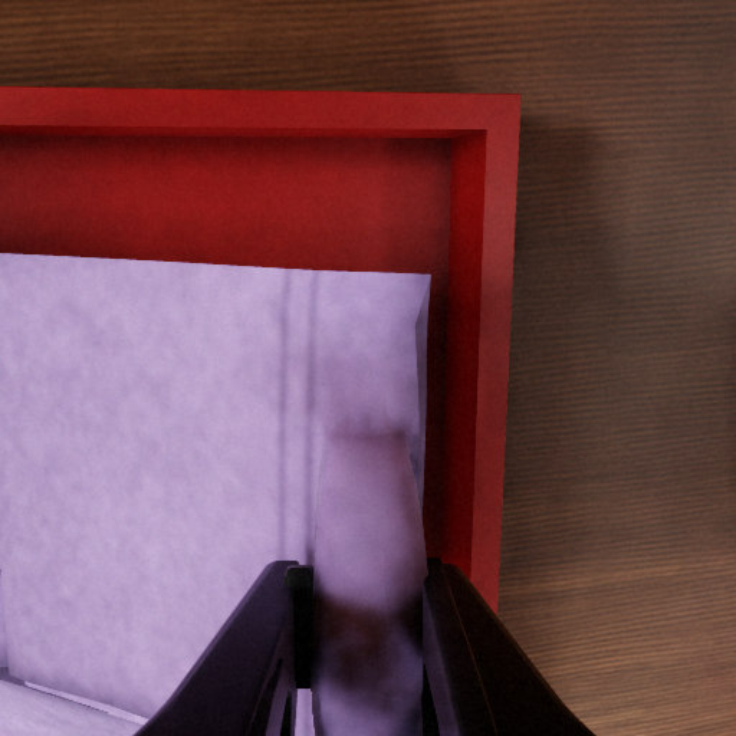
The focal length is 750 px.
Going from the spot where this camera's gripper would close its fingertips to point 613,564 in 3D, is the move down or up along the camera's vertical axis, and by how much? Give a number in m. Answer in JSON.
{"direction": "down", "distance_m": 0.038}

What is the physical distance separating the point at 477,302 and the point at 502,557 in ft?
0.329

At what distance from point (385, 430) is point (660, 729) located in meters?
0.243

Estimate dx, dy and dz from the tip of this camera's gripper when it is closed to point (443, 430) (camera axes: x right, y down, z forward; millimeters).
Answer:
(23, -10, 135)

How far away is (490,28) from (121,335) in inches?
5.73

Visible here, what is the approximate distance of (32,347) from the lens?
0.124m

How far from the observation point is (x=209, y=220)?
205 mm

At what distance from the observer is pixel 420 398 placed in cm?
9.4

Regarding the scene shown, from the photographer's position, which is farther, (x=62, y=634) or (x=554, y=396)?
(x=554, y=396)

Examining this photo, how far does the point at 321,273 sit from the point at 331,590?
0.130 feet

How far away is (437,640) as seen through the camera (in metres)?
0.067

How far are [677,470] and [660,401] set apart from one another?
2.5cm

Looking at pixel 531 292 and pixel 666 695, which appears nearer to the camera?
pixel 531 292

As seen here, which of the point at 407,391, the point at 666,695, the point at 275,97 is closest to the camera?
the point at 407,391

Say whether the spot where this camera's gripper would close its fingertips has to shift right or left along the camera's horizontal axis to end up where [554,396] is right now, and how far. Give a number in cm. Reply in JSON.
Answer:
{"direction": "right", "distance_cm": 5.9}

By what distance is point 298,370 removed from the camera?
0.319 feet

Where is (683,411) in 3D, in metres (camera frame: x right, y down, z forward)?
(0.102, 0.014, 0.242)

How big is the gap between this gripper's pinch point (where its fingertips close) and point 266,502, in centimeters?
1.9

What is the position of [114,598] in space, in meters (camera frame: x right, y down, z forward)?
(-0.043, 0.039, 0.128)

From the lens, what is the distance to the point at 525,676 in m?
0.062

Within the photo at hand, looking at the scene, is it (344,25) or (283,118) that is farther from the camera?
(344,25)

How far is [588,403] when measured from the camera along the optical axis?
23.8 cm

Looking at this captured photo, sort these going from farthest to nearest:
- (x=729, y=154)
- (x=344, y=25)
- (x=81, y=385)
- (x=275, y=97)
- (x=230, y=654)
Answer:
1. (x=729, y=154)
2. (x=344, y=25)
3. (x=275, y=97)
4. (x=81, y=385)
5. (x=230, y=654)

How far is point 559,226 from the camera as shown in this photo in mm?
223

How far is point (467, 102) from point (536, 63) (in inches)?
2.03

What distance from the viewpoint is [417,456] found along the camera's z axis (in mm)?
93

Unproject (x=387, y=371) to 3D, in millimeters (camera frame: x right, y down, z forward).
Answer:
(2, 0, 95)
